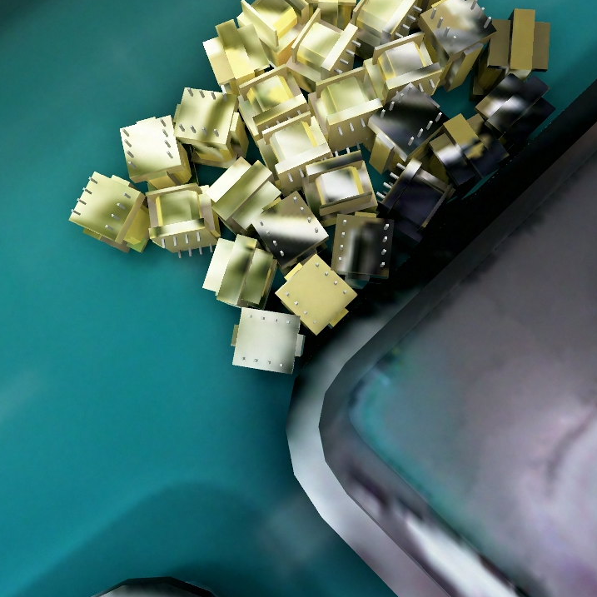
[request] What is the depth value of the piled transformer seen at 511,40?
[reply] Estimated at 8.8 centimeters.
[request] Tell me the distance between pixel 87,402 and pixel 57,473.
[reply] I'd say 2.1 centimeters.
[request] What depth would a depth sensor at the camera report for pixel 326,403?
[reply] Estimated at 7.8 centimeters.
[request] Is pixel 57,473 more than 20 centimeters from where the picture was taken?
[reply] No
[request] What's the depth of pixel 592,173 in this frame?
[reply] I'd estimate 9.5 centimeters.
